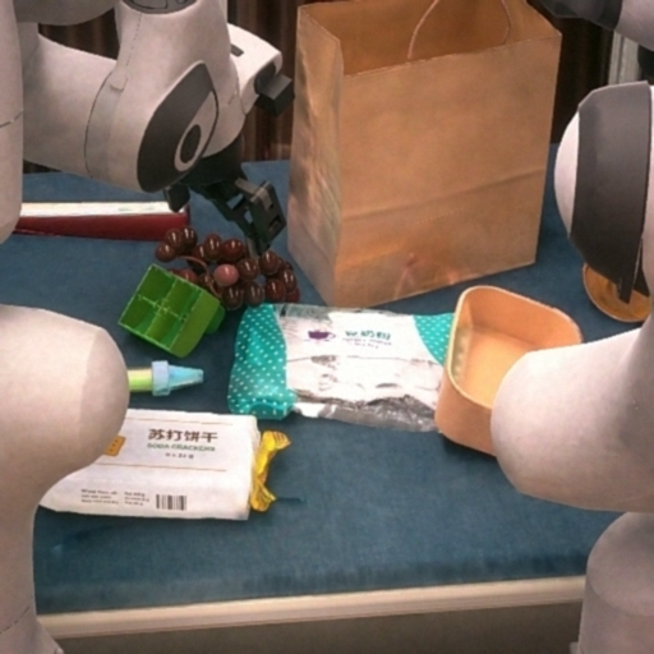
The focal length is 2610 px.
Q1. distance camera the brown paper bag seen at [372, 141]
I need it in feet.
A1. 7.6 ft.

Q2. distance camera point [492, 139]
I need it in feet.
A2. 7.7 ft.

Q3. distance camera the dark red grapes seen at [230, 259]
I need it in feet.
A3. 7.8 ft.

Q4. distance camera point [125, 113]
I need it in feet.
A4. 6.6 ft.

